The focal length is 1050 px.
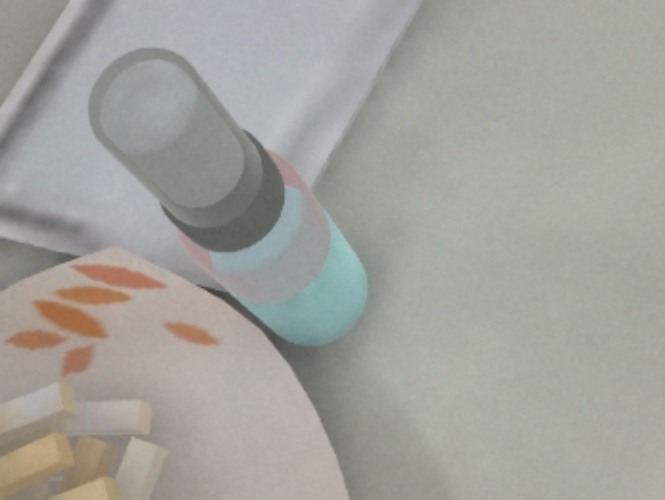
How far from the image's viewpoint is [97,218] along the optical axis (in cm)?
29.6

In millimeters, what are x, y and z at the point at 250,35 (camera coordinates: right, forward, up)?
(-24, 303, 62)

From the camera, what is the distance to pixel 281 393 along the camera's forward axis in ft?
0.835

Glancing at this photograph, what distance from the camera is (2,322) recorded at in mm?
289

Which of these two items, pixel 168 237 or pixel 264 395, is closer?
pixel 264 395

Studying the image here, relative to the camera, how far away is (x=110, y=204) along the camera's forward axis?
0.296 metres

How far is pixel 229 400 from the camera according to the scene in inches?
10.24

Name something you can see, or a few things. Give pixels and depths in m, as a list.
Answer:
- small bottle (266, 272): 0.215 m

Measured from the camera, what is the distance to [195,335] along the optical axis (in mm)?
271

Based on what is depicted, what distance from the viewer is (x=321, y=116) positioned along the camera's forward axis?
0.289 m

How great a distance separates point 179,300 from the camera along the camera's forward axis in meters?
0.277

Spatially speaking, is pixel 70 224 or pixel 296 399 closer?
pixel 296 399

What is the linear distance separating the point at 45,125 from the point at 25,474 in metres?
0.112

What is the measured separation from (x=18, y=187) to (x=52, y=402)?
0.274 ft

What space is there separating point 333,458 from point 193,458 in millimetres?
41

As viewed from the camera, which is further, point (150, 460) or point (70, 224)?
point (70, 224)

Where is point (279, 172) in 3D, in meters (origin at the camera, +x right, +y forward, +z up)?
(-0.011, 0.210, 0.016)
